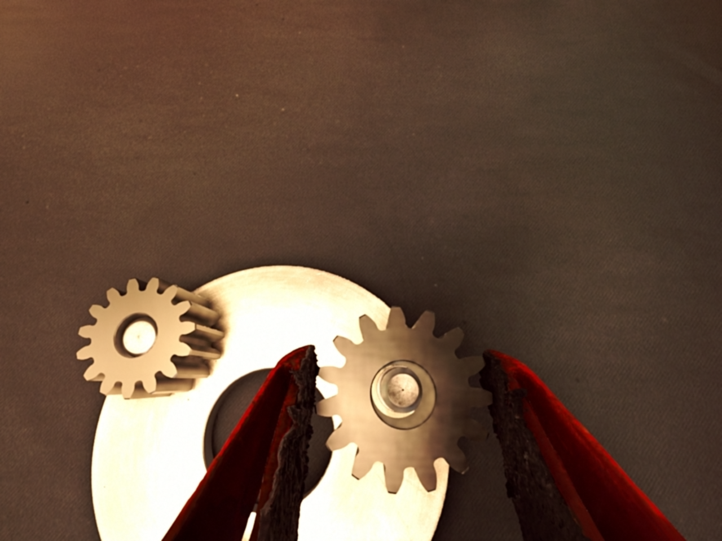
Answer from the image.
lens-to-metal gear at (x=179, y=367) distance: 5.0 inches
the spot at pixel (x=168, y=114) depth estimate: 7.8 inches
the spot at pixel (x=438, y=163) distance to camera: 7.1 inches
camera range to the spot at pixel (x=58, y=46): 8.5 inches
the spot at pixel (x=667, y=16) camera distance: 7.8 inches
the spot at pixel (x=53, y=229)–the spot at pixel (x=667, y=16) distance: 13.3 inches
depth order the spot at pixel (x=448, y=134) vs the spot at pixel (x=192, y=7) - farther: the spot at pixel (x=192, y=7)
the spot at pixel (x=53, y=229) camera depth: 7.1 inches
